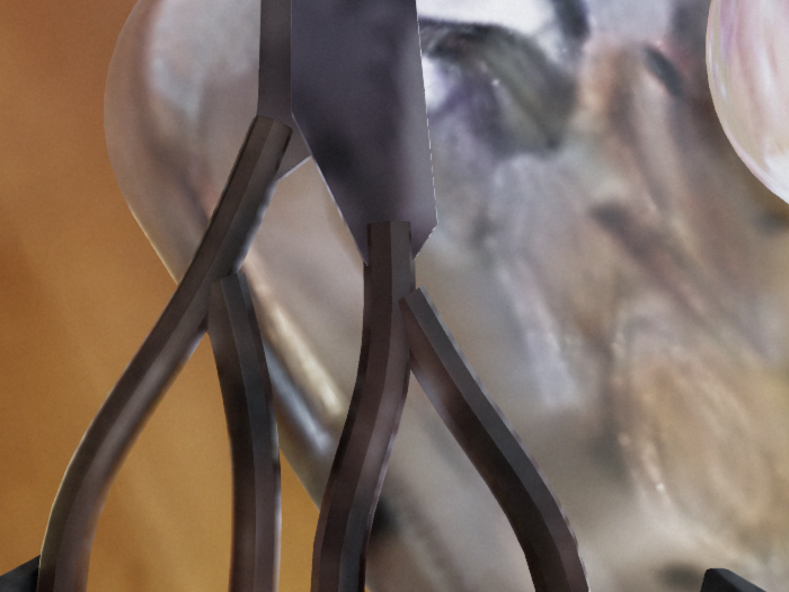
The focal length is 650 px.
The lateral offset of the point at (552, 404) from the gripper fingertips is 4 centimeters to the right.
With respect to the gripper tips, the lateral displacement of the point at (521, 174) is 3 centimeters to the right.
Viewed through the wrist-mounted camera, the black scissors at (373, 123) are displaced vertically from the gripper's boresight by 7 centimeters up.
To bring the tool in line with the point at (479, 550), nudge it right.
